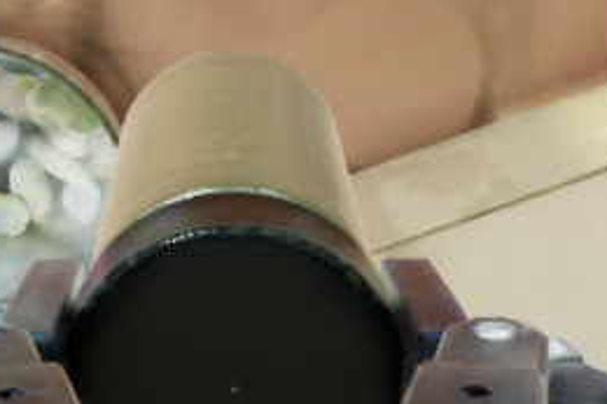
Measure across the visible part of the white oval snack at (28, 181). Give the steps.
Physical span ~ 1.7 cm
Edge pixels: (14, 163), (51, 209)
Span in pixels = sqrt((51 - 14)**2 + (209 - 163)**2) = 59 px
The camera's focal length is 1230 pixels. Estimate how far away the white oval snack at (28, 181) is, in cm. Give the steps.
Depth = focal length * physical span / span in pixels = 1230 * 1.7 / 59 = 35.4 cm
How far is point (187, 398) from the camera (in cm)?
15.9
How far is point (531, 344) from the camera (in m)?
0.13
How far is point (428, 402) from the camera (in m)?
0.10
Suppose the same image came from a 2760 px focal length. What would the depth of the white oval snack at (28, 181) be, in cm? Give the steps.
Depth = focal length * physical span / span in pixels = 2760 * 1.7 / 59 = 79.5 cm
